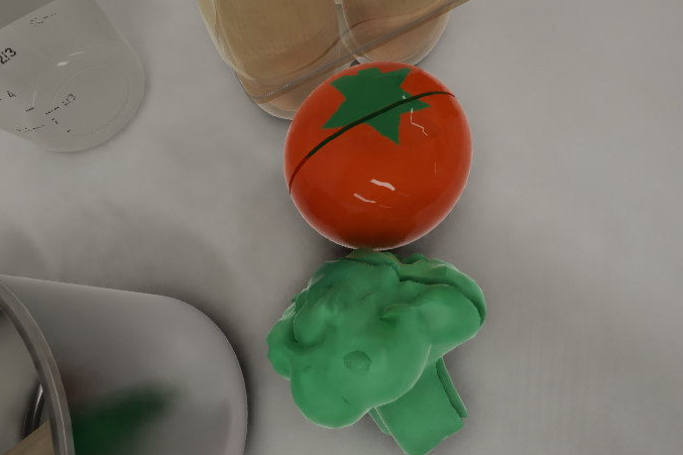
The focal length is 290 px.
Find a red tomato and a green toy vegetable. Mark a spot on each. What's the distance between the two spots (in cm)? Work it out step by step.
Red tomato: pixel (399, 160), depth ≈ 7.4 cm
Green toy vegetable: pixel (359, 314), depth ≈ 6.0 cm
Offset in the image plane ≈ 3.8 cm
Depth offset = 7.4 − 6.0 = 1.4 cm
Distance = √(offset in the image plane² + depth offset²) = √(3.8² + 1.4²) = 4.0 cm
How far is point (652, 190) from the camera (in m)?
0.106
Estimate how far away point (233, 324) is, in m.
0.112
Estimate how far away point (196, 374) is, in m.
0.078
